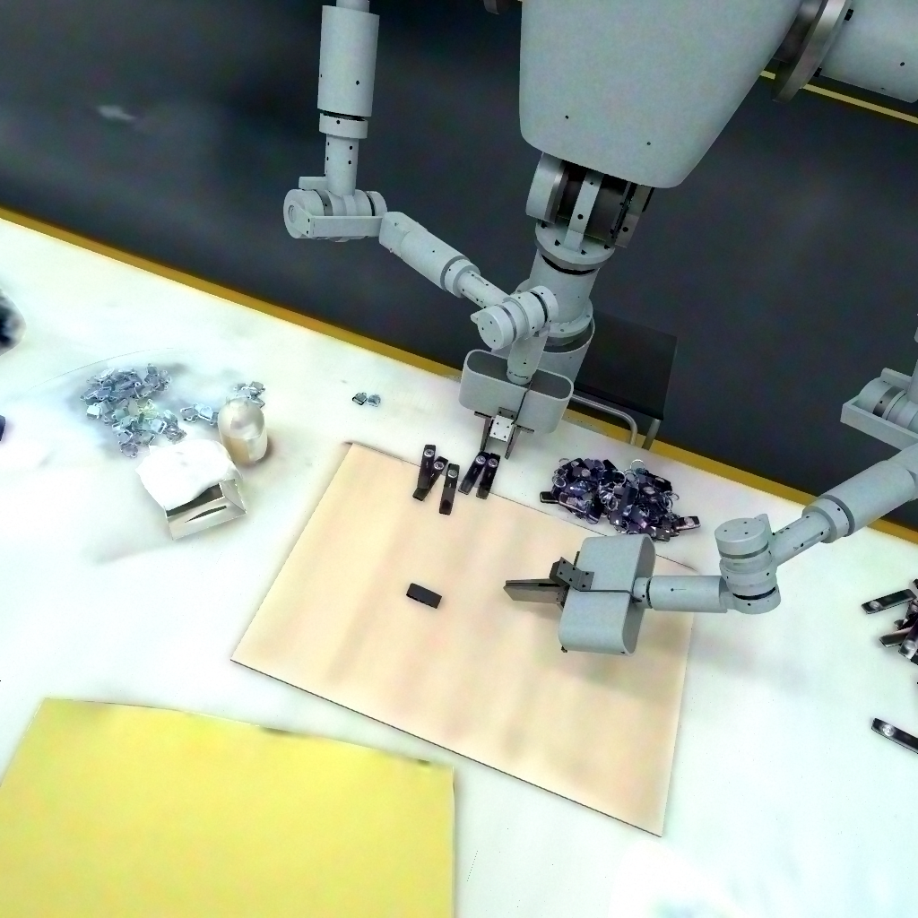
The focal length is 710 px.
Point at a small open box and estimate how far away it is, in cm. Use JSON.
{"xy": [201, 501], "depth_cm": 98.1}
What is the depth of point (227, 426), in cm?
101.4
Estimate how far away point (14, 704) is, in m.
0.855
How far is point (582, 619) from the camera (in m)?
0.844
